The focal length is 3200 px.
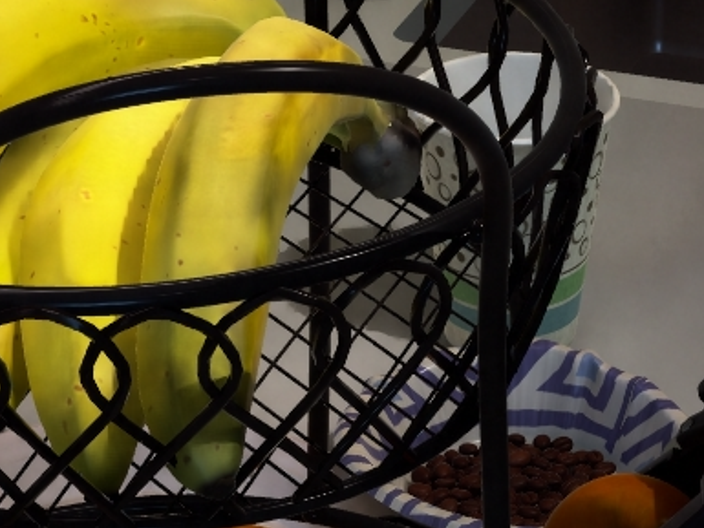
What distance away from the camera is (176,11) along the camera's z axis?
0.943m

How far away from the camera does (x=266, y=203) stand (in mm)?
822

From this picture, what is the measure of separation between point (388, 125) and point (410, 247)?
17.3 centimetres

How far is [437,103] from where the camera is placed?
28.91 inches

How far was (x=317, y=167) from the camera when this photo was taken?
3.310 feet

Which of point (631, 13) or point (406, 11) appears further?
point (631, 13)

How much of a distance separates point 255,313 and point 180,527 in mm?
57

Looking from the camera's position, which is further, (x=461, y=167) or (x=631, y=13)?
(x=631, y=13)

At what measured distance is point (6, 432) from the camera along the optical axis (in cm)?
132.0

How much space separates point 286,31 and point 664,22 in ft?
4.530

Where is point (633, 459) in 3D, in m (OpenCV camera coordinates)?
(0.115, 0.080, 1.310)

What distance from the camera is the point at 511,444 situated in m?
1.323

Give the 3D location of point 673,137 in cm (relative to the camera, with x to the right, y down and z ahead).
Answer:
(16.1, -6.3, 160.5)

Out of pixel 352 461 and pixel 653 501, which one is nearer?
pixel 653 501

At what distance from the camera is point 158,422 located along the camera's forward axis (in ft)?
2.609

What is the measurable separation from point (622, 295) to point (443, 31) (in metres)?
0.383

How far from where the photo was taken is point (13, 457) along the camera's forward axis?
130.9cm
